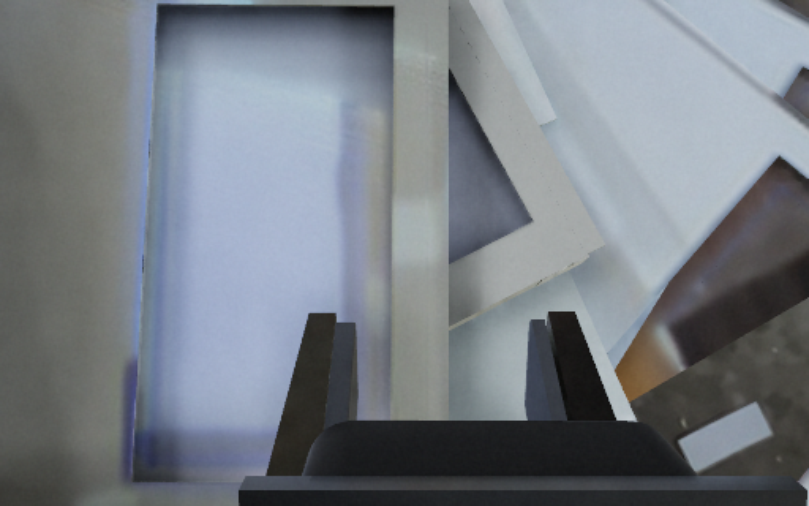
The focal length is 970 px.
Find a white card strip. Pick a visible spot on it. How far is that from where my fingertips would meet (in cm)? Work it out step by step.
Where the fingertips would meet: pixel (441, 357), depth ≈ 14.8 cm
White card strip: pixel (748, 430), depth ≈ 118.5 cm
Ahead = object depth − fingertip depth = 118.5 − 14.8 = 103.7 cm
Right of the fingertips ≈ 41.4 cm
Down from the fingertips ≈ 20.1 cm
Straight-line distance = √(ahead² + right² + down²) = √(103.7² + 41.4² + 20.1²) = 113.5 cm
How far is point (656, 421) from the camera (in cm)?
118.9
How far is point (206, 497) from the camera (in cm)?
20.0
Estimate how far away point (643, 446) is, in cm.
5.8
